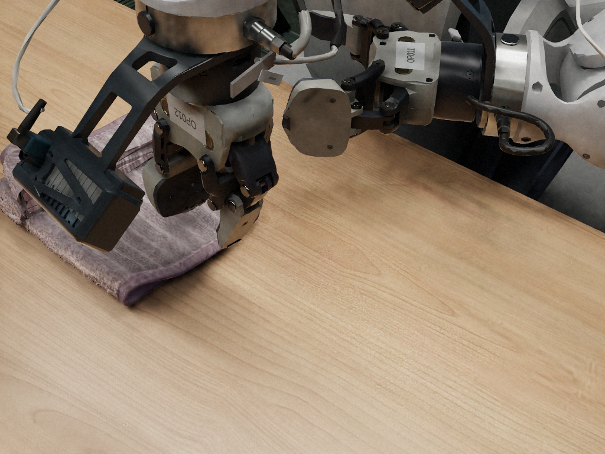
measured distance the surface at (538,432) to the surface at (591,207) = 604 mm
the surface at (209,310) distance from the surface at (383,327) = 114 mm
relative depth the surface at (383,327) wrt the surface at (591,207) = -497 mm
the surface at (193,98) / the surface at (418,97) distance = 203 mm
